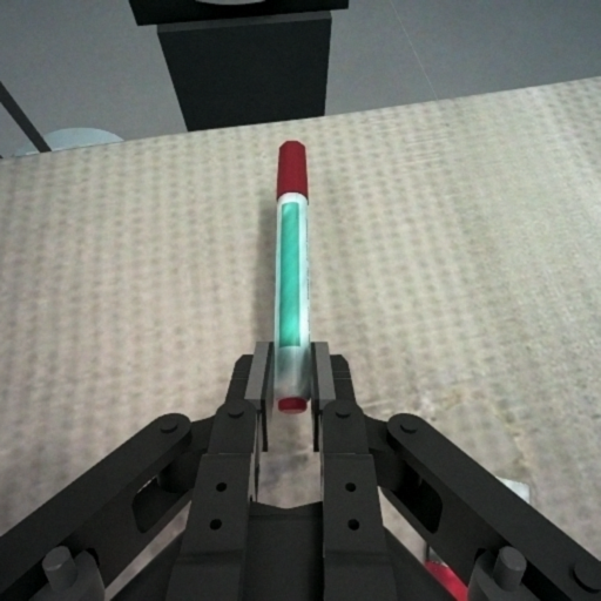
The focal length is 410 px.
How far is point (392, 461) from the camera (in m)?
0.115
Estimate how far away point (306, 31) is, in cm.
34.1
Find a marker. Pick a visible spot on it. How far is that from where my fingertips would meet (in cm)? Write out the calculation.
Where the fingertips would meet: at (292, 372), depth ≈ 16.0 cm
Marker: at (294, 353), depth ≈ 16.3 cm
Forward = object depth − fingertip depth = 16.3 − 16.0 = 0.3 cm
Right of the fingertips ≈ 0.1 cm
Down from the fingertips ≈ -0.7 cm
Straight-line distance = √(forward² + right² + down²) = √(0.3² + 0.1² + (-0.7)²) = 0.8 cm
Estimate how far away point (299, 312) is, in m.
0.172
